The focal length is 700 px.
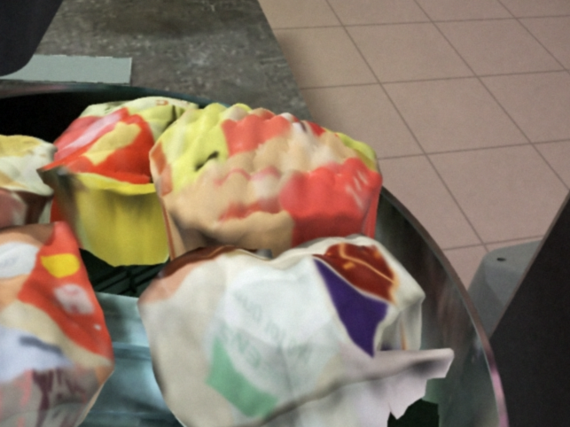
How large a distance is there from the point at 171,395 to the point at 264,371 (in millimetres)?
23

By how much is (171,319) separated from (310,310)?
0.034 m

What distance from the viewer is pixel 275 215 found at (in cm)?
18.8

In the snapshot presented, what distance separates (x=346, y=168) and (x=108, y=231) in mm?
73

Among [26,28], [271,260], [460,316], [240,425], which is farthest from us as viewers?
[460,316]

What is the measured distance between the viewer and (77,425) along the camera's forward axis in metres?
0.182

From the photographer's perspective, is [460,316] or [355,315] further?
[460,316]

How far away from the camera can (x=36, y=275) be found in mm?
180

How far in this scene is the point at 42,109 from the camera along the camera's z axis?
0.838 ft

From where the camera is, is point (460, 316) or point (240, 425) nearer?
point (240, 425)

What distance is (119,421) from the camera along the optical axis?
0.189m

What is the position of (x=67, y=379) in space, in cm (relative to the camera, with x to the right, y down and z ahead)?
(-5.2, 4.0, 16.6)

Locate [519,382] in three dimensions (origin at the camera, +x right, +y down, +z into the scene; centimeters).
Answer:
(16.9, 12.2, 51.2)

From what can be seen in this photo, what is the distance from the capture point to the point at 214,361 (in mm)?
169

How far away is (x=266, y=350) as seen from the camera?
0.169 meters

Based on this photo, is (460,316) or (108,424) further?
(460,316)

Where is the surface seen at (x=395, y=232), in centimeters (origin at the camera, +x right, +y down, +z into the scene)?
(3.7, 0.6, 23.5)

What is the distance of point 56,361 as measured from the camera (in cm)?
16.5

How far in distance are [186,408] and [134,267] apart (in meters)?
0.079

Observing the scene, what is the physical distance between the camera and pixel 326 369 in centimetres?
16.0

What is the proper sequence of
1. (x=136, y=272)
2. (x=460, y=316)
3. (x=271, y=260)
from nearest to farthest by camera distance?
(x=271, y=260) → (x=460, y=316) → (x=136, y=272)

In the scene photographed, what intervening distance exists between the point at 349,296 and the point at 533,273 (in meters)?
0.343
